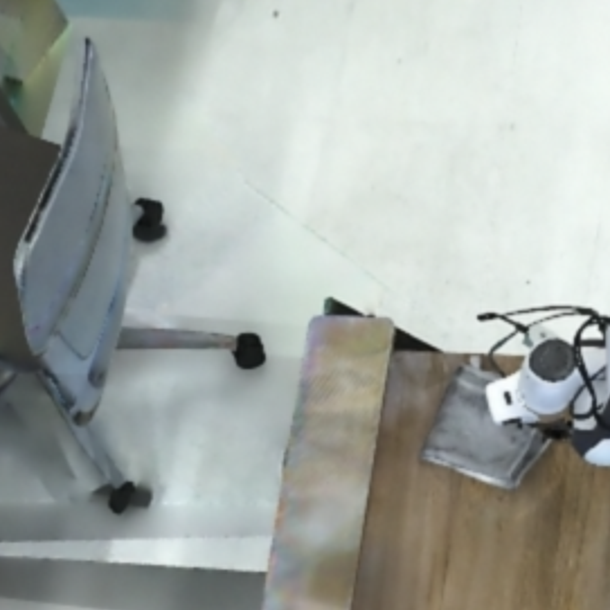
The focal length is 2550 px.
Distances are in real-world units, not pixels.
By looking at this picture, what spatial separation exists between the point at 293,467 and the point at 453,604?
0.34m

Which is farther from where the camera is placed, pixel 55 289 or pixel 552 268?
pixel 552 268

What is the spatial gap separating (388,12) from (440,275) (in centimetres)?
66.0

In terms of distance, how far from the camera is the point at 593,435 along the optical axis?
3.73 metres

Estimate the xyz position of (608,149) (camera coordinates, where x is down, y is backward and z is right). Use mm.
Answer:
(-316, -5212, 619)

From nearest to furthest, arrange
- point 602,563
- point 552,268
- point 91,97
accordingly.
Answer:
point 602,563, point 91,97, point 552,268

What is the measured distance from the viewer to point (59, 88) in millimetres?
5601

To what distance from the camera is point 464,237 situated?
17.047ft

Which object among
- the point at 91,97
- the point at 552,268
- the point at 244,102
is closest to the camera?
the point at 91,97

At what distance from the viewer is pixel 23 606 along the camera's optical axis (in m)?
5.04

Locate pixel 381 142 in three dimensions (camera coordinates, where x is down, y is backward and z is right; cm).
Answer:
(-33.9, -534.5, 16.0)

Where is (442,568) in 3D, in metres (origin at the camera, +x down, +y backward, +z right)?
(0.426, -4.108, 0.222)

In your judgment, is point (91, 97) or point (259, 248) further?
point (259, 248)

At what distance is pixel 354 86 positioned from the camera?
5425 mm

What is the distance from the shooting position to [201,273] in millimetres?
5302

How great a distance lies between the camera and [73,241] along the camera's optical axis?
4.47 meters

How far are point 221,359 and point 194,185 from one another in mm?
422

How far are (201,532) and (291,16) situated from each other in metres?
1.20

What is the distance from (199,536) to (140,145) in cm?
93.4

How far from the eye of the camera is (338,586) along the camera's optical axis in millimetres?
3996

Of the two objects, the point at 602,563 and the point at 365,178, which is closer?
the point at 602,563

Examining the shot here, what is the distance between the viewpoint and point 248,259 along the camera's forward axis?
17.356 feet

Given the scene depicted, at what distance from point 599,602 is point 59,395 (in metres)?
1.18
